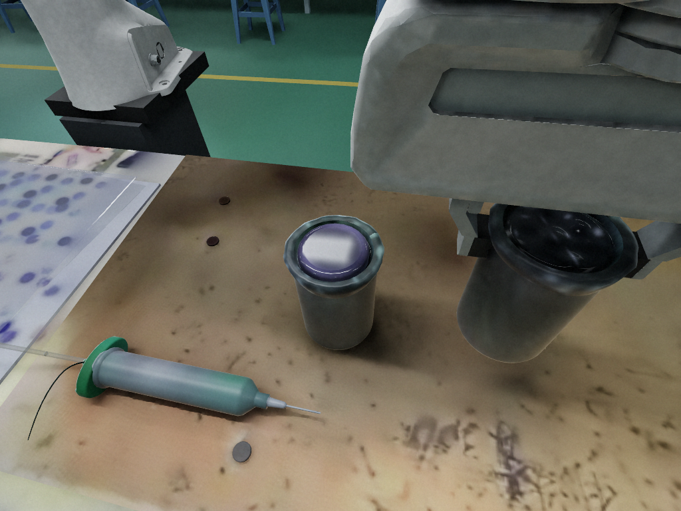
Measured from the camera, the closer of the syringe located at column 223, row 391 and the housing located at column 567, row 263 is the housing.
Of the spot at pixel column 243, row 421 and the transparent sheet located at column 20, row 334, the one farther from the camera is the transparent sheet located at column 20, row 334.
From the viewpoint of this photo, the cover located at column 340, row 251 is 227 mm away.
